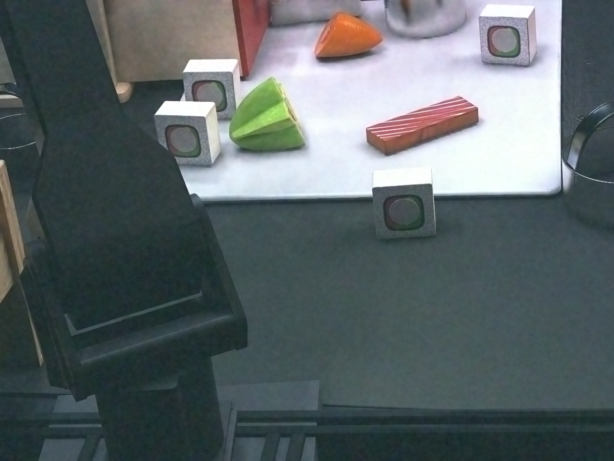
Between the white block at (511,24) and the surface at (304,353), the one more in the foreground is the surface at (304,353).
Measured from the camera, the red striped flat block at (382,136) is 107.9 cm away.
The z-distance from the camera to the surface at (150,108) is 119.8 cm.
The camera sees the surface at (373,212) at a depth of 103.0 cm.
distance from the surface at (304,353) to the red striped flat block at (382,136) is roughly 22.5 cm
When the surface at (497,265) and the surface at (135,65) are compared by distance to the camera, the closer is the surface at (497,265).
